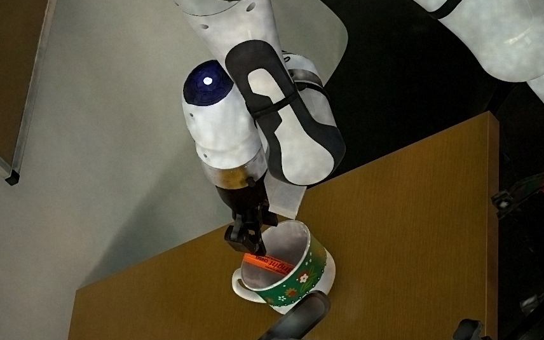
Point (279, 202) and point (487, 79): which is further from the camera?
point (487, 79)
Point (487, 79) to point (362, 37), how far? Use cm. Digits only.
32
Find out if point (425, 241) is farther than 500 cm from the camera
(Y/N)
N.
